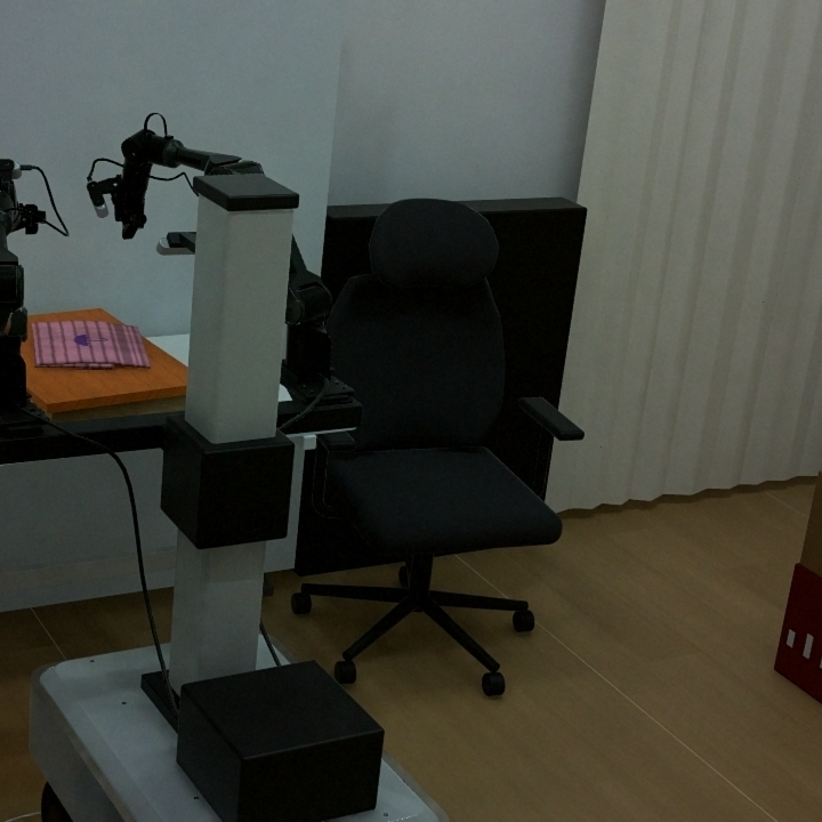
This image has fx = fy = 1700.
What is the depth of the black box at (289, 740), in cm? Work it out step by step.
True span ≈ 35.8 cm
Endpoints: (176, 740), (383, 740)
Apparent span = 383 − 176 = 207 px
Distance = focal length × true span ÷ apparent span = 1700 × 35.8 ÷ 207 = 294.0 cm
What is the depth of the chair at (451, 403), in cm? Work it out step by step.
True span ≈ 98.9 cm
Endpoints: (425, 614), (476, 211)
Apparent span = √((476 − 425)² + (614 − 211)²) = 406 px
Distance = focal length × true span ÷ apparent span = 1700 × 98.9 ÷ 406 = 414.1 cm
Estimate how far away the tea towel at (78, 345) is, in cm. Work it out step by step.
True span ≈ 23.4 cm
Endpoints: (33, 345), (143, 345)
Apparent span = 143 − 33 = 110 px
Distance = focal length × true span ÷ apparent span = 1700 × 23.4 ÷ 110 = 361.6 cm
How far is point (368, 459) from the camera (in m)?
4.18
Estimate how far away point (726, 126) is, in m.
4.77
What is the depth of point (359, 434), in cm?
415.5
